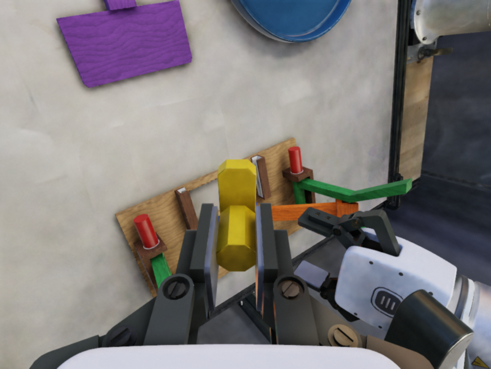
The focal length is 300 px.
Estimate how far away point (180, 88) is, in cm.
37.5
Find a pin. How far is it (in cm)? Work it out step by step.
Location: (143, 223)
Opposite edges: (139, 215), (152, 247)
Size in pixels = √((152 - 139)² + (247 - 215)²) = 35 px
True size ≈ 4.4 cm
Distance from the camera = focal length · true size / size in pixels = 300 · 4.4 / 35 = 37.7 cm
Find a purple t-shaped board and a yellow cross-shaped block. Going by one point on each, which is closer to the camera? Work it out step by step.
Purple t-shaped board: pixel (126, 43), depth ≈ 32.1 cm
Yellow cross-shaped block: pixel (240, 207), depth ≈ 14.6 cm
Compare the depths: 14.6 < 32.1
Closer to the camera: yellow cross-shaped block
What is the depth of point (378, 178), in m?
0.69
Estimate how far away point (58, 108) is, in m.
0.31
